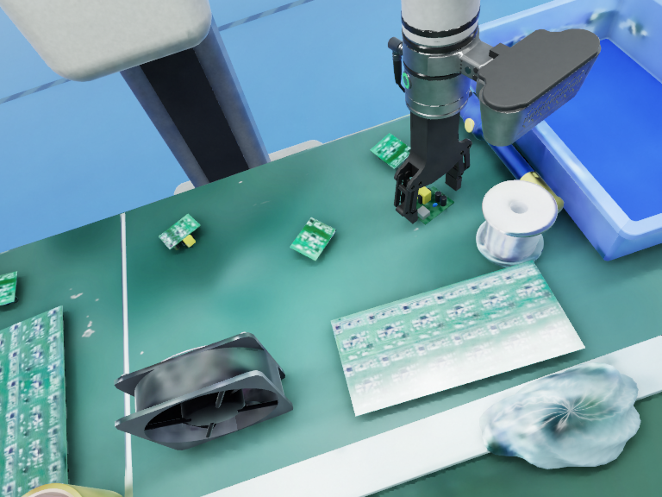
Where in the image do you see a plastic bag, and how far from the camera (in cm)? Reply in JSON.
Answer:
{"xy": [581, 409], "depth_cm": 37.5}

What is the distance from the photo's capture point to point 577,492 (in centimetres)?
37.3

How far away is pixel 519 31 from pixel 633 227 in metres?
0.344

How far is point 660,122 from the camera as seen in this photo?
547 mm

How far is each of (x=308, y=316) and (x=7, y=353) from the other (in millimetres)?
351

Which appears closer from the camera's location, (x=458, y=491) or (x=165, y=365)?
(x=165, y=365)

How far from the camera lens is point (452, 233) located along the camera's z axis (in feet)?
1.693

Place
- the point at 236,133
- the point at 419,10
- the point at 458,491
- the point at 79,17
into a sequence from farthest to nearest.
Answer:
the point at 236,133, the point at 79,17, the point at 458,491, the point at 419,10

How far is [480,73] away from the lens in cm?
31.0

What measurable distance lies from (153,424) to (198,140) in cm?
61.7

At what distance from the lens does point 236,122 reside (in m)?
0.855

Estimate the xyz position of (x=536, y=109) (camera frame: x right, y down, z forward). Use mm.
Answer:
(142, -96, 306)

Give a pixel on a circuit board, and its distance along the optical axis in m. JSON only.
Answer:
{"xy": [390, 157], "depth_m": 0.575}

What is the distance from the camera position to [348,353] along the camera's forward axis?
17.34 inches

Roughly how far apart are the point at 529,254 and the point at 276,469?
338 millimetres

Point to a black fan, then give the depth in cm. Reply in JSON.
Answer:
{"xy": [196, 417], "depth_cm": 37.9}

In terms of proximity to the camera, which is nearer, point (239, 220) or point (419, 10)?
point (419, 10)

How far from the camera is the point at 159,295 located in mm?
539

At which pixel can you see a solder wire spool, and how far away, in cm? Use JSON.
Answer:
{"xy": [505, 223], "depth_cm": 43.8}

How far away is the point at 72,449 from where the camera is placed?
454 millimetres

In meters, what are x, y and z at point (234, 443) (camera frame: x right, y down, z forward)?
(-0.093, 0.190, 0.430)
